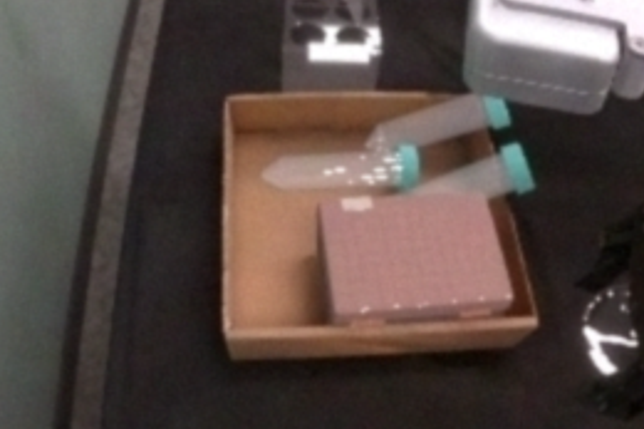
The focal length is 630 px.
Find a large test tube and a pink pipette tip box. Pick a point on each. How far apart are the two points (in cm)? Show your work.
Large test tube: at (474, 179), depth ≈ 41.2 cm
Pink pipette tip box: at (444, 264), depth ≈ 38.3 cm
Offset across the image ≈ 6.8 cm
Depth offset = 41.2 - 38.3 = 2.9 cm
Total distance = √(offset across the image² + depth offset²) = √(6.8² + 2.9²) = 7.4 cm
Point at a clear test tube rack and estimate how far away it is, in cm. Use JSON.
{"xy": [333, 50], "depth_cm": 44.4}
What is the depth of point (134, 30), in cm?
163.0
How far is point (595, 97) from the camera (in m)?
0.15
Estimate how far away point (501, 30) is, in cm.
14.5
